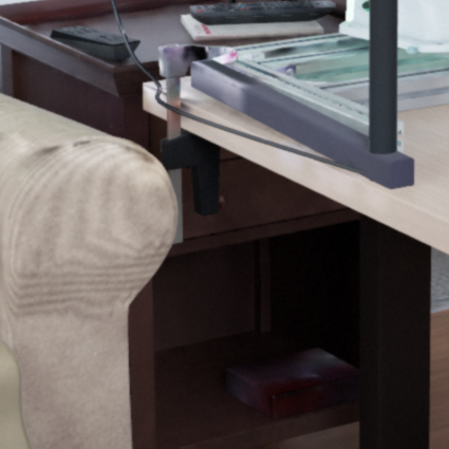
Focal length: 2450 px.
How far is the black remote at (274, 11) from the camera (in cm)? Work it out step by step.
True size ~ 20.8 cm
Edge pixels: (191, 15), (334, 9)
Apparent size = sqrt((334 - 191)**2 + (15 - 9)**2) = 143 px
Depth = focal length * true size / apparent size = 2450 * 20.8 / 143 = 356.4 cm
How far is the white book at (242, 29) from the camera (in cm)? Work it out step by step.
True size ~ 19.7 cm
Edge pixels: (185, 27), (323, 33)
Apparent size = sqrt((323 - 185)**2 + (33 - 27)**2) = 138 px
Depth = focal length * true size / apparent size = 2450 * 19.7 / 138 = 349.7 cm
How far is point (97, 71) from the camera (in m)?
3.250
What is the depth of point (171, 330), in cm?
381.3
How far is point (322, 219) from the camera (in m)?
3.479
